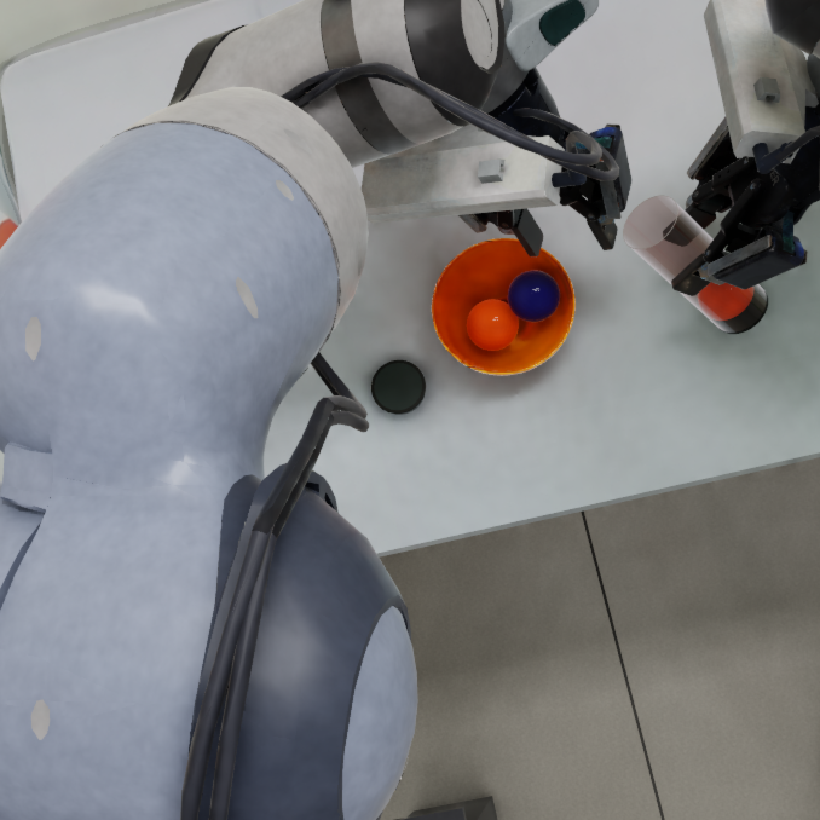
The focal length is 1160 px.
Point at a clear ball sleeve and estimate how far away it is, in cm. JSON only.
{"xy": [679, 236], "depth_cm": 83.5}
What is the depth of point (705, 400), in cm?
94.3
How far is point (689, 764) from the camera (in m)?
1.55
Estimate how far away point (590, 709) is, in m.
1.59
